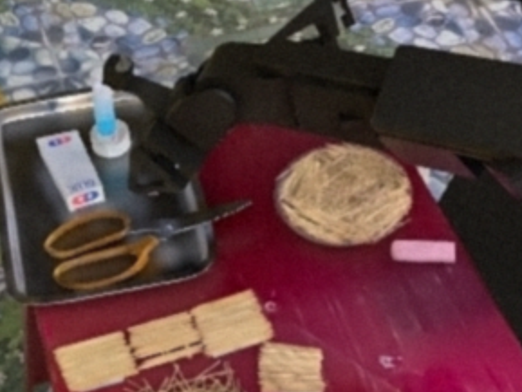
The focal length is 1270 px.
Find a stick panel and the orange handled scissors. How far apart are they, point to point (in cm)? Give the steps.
Stick panel: at (280, 373), depth ≈ 122.2 cm
Orange handled scissors: at (186, 221), depth ≈ 134.0 cm
Offset across the image ≈ 17.1 cm
Depth offset = 134.0 − 122.2 = 11.8 cm
Straight-line distance = √(offset across the image² + depth offset²) = √(17.1² + 11.8²) = 20.8 cm
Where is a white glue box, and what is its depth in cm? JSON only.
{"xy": [65, 158], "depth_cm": 140.7}
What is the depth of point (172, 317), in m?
1.273
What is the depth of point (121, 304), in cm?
129.0
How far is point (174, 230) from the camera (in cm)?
133.4
